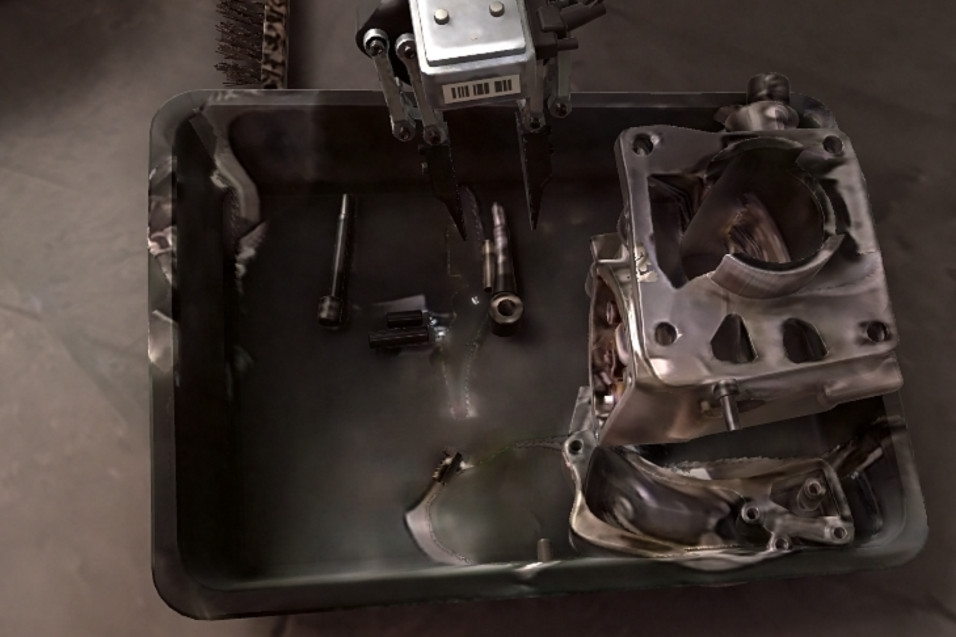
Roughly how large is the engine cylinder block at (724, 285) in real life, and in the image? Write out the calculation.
Real span ≈ 13.8 cm
Opposite edges: (692, 130), (754, 425)
Span in the image = √((754 - 692)² + (425 - 130)²) = 301 px
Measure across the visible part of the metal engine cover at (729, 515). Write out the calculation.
Real span ≈ 13.5 cm
Opposite edges: (561, 463), (828, 546)
Span in the image = √((828 - 561)² + (546 - 463)²) = 280 px
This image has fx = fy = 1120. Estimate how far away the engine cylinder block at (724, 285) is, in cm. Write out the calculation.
Distance from the camera = focal length · real span / span in the image = 1120 · 13.8 / 301 = 51.3 cm
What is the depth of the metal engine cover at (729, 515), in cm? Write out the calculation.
Distance from the camera = focal length · real span / span in the image = 1120 · 13.5 / 280 = 54.0 cm
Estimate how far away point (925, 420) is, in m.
0.625
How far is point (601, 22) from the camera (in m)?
0.693
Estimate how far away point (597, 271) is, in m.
0.524
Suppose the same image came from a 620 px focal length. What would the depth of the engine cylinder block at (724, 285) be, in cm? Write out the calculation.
Distance from the camera = focal length · real span / span in the image = 620 · 13.8 / 301 = 28.4 cm
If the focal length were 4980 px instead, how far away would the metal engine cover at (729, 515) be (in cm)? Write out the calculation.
Distance from the camera = focal length · real span / span in the image = 4980 · 13.5 / 280 = 240.1 cm
